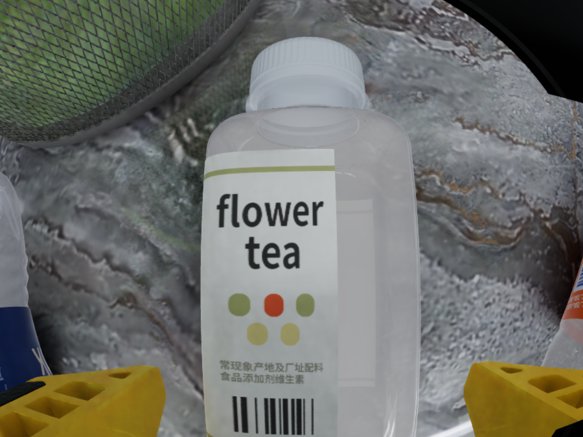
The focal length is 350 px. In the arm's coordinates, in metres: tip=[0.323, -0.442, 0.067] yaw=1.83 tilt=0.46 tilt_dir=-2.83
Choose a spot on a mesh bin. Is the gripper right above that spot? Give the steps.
Mesh bin: pixel (190, 60)
Where the gripper would land: (314, 359)
Gap right in the image ~ -0.058 m
Gap up in the image ~ 0.132 m
Image right, in the arm's axes = (cos(yaw), sin(yaw)) = (cos(1.83), sin(1.83)) = (-0.256, 0.967)
Image up, in the arm's axes = (-sin(yaw), cos(yaw)) = (-0.967, -0.256)
Move = gap right * image right + gap up * image up = -0.058 * (-0.256, 0.967) + 0.132 * (-0.967, -0.256) = (-0.113, -0.090) m
Target = tip + move = (0.323, -0.442) + (-0.113, -0.090) = (0.210, -0.532) m
Length of the move = sqrt((-0.113)**2 + (-0.090)**2) = 0.144 m
Lined up (within 0.02 m)? 0.144 >= 0.02, so no
